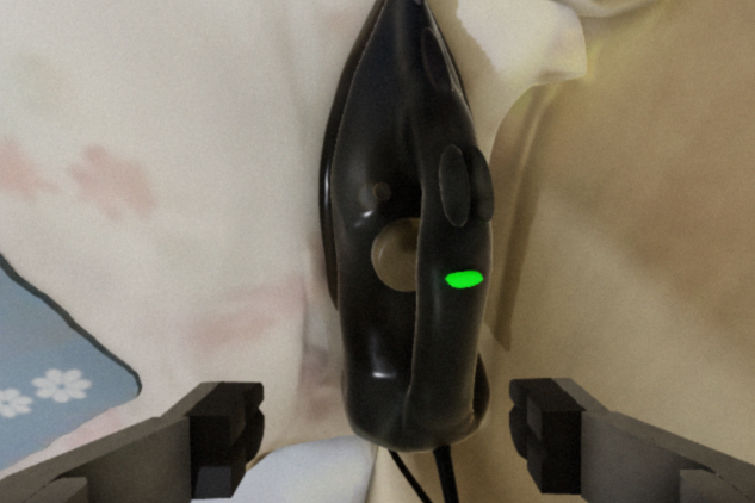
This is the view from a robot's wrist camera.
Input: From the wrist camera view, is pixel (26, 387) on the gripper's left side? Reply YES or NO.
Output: YES
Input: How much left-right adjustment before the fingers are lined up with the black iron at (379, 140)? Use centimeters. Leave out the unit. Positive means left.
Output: 0.4
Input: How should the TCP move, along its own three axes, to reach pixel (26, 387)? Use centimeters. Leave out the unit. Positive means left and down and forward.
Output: (21.3, 4.8, 9.8)
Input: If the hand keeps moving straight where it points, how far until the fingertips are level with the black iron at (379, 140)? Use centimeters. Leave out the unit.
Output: 8.3
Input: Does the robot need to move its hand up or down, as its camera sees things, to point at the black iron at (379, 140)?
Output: up
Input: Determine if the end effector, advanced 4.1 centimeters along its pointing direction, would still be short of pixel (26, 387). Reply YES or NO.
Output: YES
